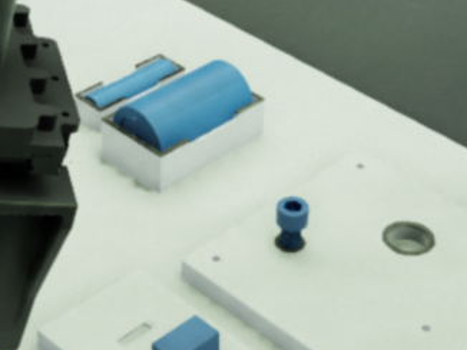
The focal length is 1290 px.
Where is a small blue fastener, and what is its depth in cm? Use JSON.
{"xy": [297, 215], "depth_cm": 50.9}
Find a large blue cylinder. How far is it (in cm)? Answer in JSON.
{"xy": [142, 116], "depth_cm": 55.6}
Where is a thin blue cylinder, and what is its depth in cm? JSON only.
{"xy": [129, 85], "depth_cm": 61.0}
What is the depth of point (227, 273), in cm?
50.6
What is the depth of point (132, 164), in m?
0.568
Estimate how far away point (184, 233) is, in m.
0.539
